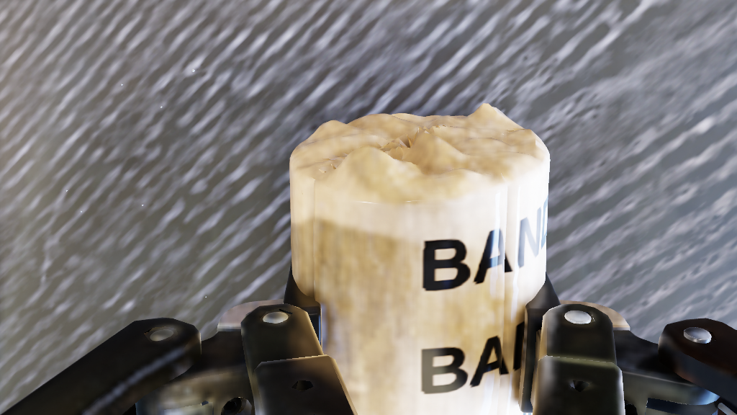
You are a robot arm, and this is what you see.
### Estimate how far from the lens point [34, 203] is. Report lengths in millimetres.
approx. 223 mm

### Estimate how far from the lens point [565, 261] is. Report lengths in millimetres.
approx. 229 mm

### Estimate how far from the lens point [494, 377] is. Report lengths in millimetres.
approx. 154 mm

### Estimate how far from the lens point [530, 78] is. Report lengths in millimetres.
approx. 212 mm

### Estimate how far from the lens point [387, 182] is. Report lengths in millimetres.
approx. 140 mm

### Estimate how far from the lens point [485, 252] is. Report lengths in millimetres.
approx. 144 mm

